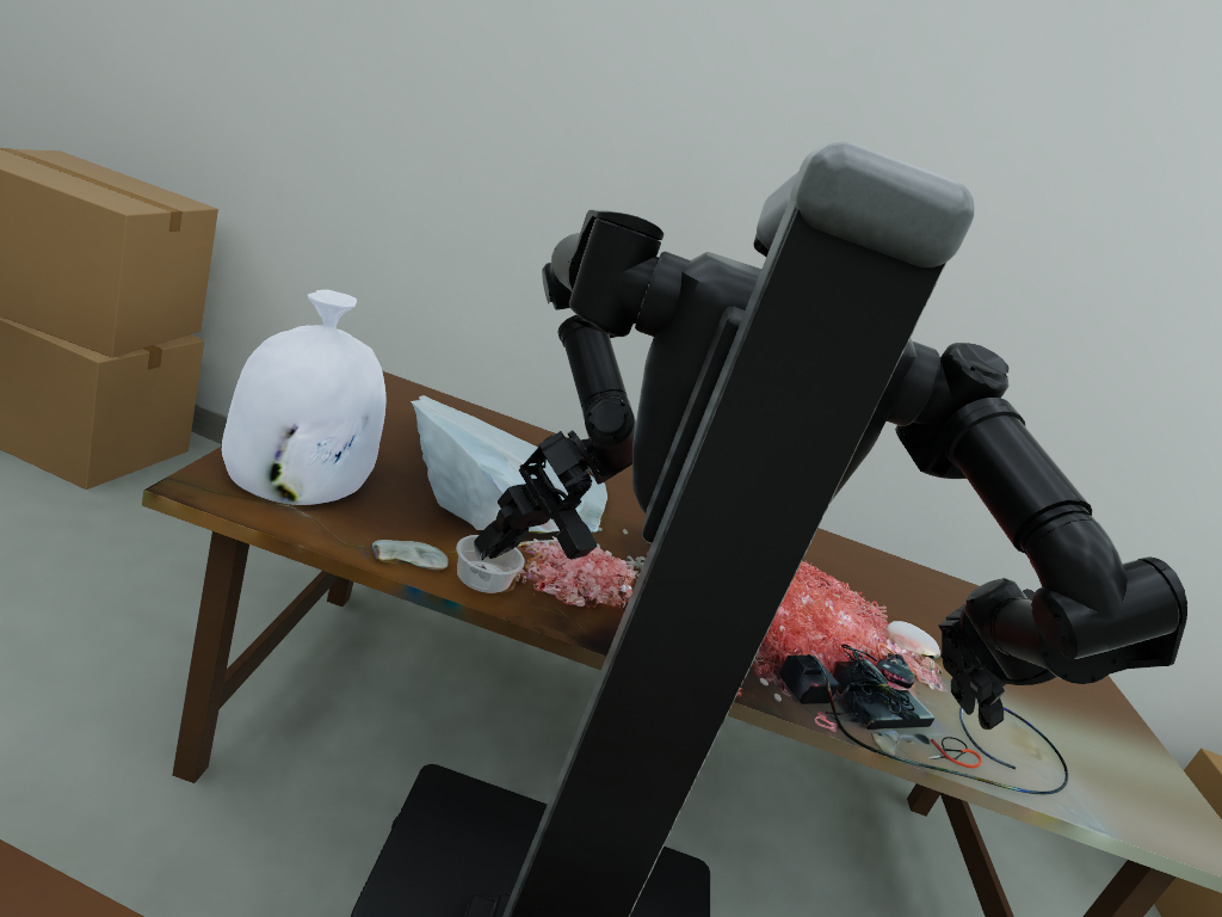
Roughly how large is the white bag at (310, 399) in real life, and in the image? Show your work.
Actual size ≈ 38.4 cm
Edge pixels: (286, 503), (336, 292)
Size in pixels = √((336 - 286)² + (503 - 292)²) = 217 px
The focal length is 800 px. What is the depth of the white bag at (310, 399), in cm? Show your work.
Depth = focal length × actual size / size in pixels = 800 × 38.4 / 217 = 141.6 cm
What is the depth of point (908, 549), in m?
2.488
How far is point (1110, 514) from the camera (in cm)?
232.5
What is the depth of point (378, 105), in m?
2.432
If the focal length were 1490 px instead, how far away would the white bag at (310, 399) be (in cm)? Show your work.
Depth = focal length × actual size / size in pixels = 1490 × 38.4 / 217 = 263.7 cm
